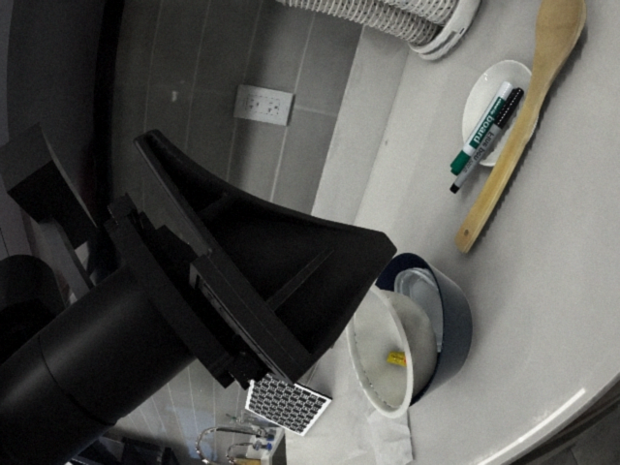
[request] Depth of the green marker at [484, 119] from the viewer?
(a) 0.26 m
(b) 0.14 m
[reply] (a)
[request] Judging by depth only, is the white bowl at [372, 324] nearer to the viewer than the wooden spoon at [555, 15]?
(a) Yes
(b) No
[reply] (b)
[request] Can you estimate how far the green marker at [484, 119] is from the white tray at [441, 46]?
(a) 0.55 m
(b) 0.91 m
(c) 0.33 m
(d) 0.20 m
[reply] (d)
